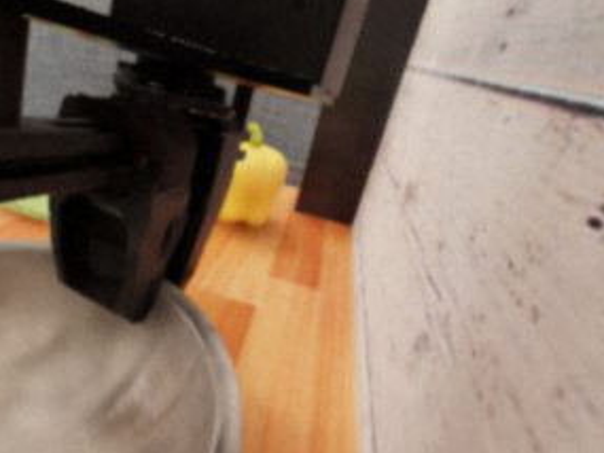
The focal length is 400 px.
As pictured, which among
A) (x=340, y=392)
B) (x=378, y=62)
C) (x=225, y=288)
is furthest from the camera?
(x=378, y=62)

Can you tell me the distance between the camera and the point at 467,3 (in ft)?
0.553

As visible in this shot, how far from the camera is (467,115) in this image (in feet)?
0.433

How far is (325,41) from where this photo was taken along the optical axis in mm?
70

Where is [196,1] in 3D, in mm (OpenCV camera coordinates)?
(-20, -42, 72)

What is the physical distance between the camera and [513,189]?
0.299 ft

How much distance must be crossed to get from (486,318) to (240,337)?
114 mm

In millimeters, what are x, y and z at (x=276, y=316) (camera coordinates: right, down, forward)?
(-14, 44, 197)

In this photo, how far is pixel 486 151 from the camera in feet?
0.362

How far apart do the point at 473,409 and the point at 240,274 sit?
0.155 meters

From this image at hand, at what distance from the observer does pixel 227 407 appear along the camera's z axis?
0.249ft

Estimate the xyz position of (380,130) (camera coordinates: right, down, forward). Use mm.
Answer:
(51, -68, 294)

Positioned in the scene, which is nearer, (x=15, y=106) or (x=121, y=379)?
(x=15, y=106)

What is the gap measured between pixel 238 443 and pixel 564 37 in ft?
0.325

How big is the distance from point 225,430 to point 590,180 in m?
0.071

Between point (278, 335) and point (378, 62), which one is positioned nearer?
point (278, 335)

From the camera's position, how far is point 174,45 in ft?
0.200

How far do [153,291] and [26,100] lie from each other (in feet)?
1.402

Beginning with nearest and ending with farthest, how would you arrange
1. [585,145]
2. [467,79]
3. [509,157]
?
1. [585,145]
2. [509,157]
3. [467,79]

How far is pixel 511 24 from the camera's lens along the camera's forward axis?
0.385ft

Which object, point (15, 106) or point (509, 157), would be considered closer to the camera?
point (15, 106)

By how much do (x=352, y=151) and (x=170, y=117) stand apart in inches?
9.28

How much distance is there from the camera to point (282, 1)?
0.069 meters
